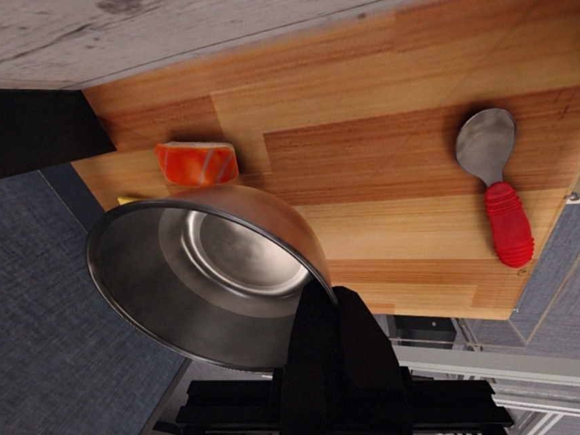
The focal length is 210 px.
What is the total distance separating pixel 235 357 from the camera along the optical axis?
13.3 cm

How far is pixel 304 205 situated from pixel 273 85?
0.086m

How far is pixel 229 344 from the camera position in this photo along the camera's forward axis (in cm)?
13.9

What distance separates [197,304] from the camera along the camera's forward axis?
149 millimetres

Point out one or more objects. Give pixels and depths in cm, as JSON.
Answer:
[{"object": "spoon", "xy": [508, 231], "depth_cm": 12.6}, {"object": "metal bowl", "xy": [179, 249], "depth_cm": 14.4}, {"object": "orange salmon", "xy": [222, 160], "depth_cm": 15.1}]

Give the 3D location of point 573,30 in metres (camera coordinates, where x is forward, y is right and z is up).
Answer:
(0.086, 0.137, 0.090)

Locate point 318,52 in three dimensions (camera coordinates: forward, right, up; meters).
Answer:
(0.119, 0.018, 0.095)

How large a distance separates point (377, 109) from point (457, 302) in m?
0.190

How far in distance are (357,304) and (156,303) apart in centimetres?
11.8

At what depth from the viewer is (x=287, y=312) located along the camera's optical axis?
0.472ft

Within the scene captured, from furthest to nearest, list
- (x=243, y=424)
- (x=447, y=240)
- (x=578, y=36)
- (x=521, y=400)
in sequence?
(x=521, y=400) → (x=447, y=240) → (x=578, y=36) → (x=243, y=424)

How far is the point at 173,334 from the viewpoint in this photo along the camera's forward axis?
5.23 inches

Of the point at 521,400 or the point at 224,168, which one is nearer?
the point at 224,168

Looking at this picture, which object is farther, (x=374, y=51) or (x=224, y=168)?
(x=224, y=168)

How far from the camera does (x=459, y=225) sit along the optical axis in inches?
5.75

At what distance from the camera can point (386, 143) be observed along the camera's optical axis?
133mm

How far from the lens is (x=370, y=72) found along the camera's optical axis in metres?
0.117

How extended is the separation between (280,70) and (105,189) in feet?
0.663
